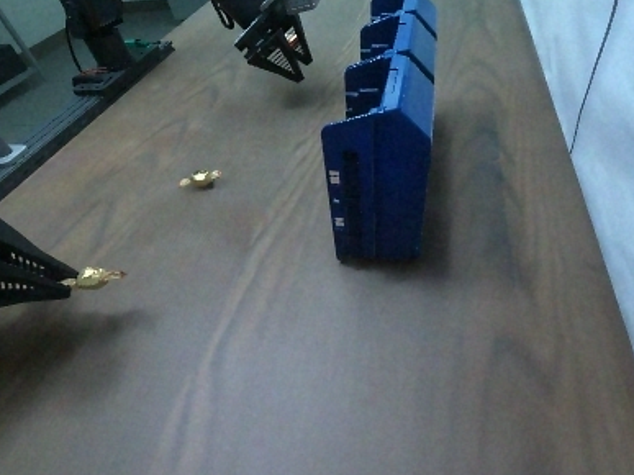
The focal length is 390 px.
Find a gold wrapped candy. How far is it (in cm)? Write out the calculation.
Pixel: (197, 177)
Edge pixels: (178, 182), (222, 173)
Size in the image = √((222 − 178)² + (182 − 173)²) = 45 px
True size ≈ 5.9 cm
Depth = focal length × true size ÷ size in the image = 390 × 5.9 ÷ 45 = 51.1 cm
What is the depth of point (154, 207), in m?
0.489
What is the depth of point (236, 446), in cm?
28.5
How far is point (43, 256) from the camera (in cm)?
33.6
